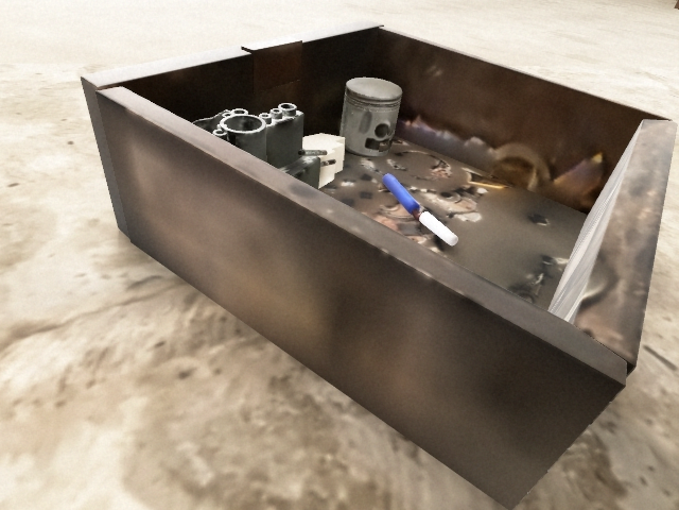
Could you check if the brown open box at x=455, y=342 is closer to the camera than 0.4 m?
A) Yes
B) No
A
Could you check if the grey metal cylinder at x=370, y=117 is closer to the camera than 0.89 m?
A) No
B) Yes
B
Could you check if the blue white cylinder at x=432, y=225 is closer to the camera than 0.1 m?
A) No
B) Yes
A
